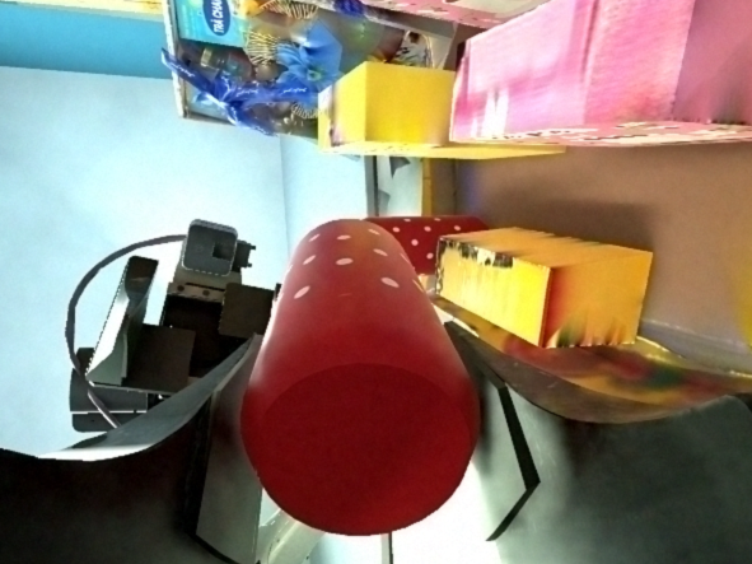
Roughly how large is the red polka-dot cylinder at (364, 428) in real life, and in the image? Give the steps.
Real span ≈ 8.3 cm
Opposite edges: (285, 274), (414, 524)
Span in pixels = √((414 - 285)² + (524 - 274)²) = 281 px
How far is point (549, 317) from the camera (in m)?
0.259
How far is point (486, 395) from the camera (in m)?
0.099
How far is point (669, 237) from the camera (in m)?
0.264
